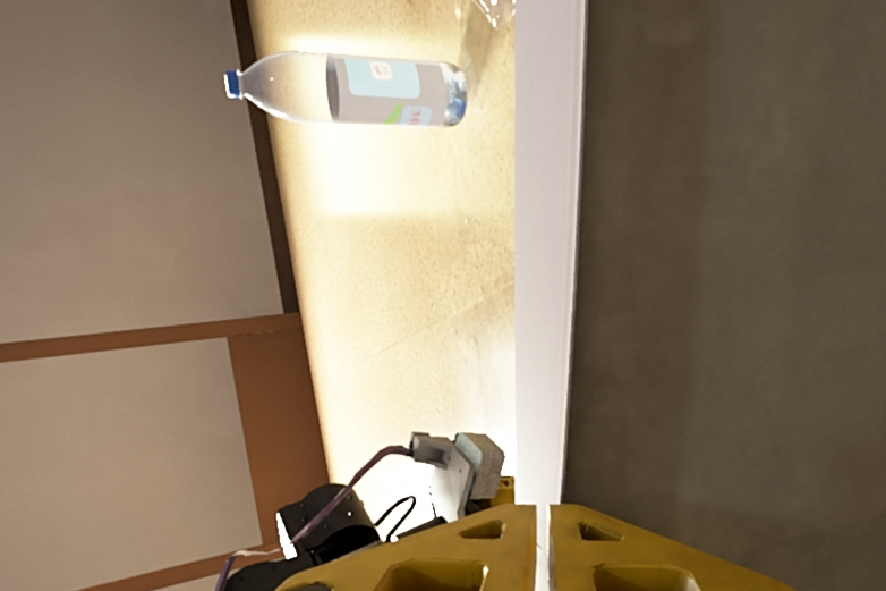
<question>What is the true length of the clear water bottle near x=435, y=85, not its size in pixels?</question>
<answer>300mm.</answer>
